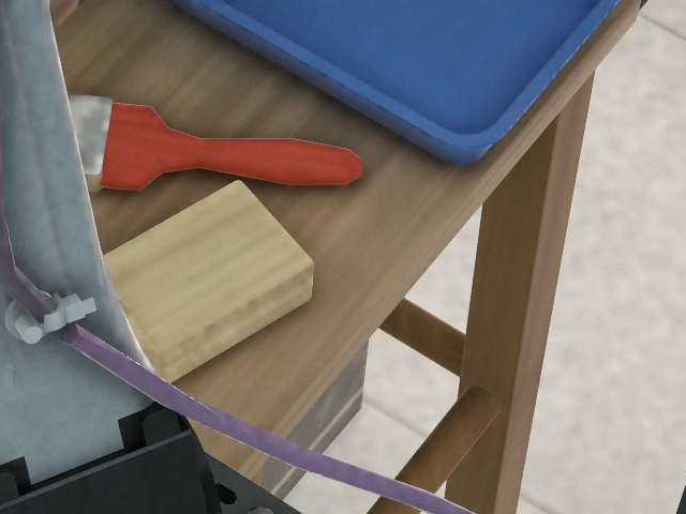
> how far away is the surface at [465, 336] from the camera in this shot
About 1.61m.
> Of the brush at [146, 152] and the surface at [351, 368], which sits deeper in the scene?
The surface at [351, 368].
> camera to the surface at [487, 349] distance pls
About 1.61m.
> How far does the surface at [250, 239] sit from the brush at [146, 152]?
About 0.08m.
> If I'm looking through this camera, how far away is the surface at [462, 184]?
About 1.29m.
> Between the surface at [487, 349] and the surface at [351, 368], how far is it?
About 0.86m.
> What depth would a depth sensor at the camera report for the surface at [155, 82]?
About 1.31m.
